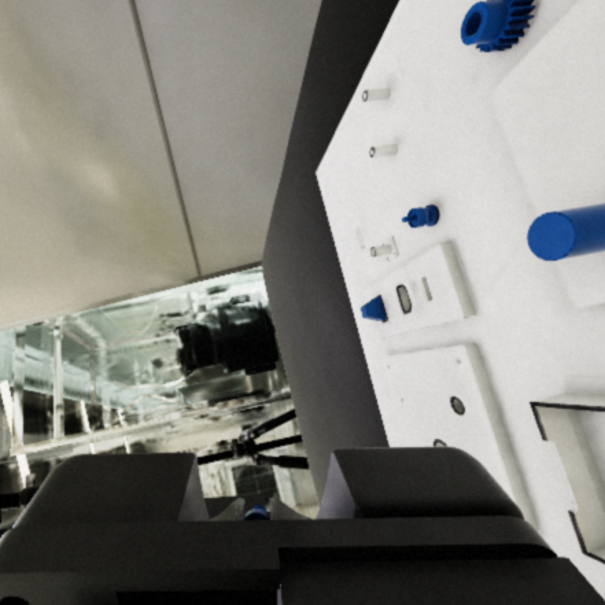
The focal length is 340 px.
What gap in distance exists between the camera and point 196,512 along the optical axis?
46 mm

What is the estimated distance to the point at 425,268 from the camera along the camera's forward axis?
0.831 ft

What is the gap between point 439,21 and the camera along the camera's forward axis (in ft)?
0.715

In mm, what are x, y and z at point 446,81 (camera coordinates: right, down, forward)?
(76, -128, 221)

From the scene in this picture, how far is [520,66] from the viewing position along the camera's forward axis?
0.166 metres

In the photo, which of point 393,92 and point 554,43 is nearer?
point 554,43

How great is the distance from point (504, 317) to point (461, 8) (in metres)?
0.167

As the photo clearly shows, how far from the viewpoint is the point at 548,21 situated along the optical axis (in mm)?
168

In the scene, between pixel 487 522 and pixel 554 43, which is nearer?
pixel 487 522

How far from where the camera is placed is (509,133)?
6.93 inches

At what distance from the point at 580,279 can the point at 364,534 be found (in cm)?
16.2

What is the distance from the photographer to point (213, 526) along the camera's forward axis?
0.113 feet

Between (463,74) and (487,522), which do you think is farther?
(463,74)

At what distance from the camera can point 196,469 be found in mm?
46

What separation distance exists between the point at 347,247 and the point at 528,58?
22.5 cm

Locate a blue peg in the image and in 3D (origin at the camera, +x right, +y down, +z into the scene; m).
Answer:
[602,220], at (0.087, -0.025, 0.125)

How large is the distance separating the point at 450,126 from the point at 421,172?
34 millimetres

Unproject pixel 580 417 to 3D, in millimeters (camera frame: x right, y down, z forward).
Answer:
(123, 55, 185)

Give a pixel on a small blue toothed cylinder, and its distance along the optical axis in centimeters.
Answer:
(480, 29), 17.1 centimeters
